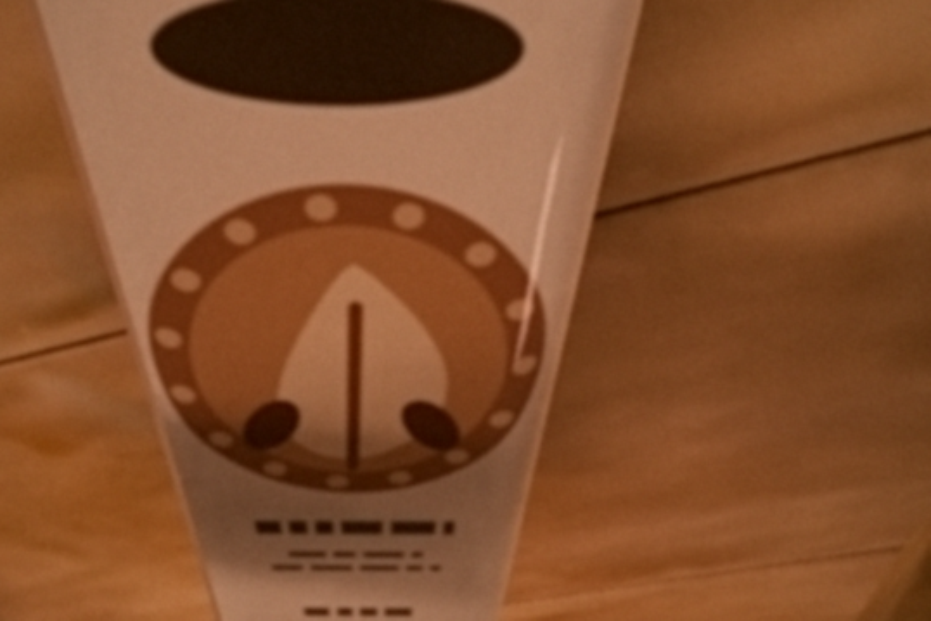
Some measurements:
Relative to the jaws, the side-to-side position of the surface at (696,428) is 8.3cm to the right.
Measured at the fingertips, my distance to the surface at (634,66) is 7.1cm.
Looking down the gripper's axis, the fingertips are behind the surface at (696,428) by 4.7cm.
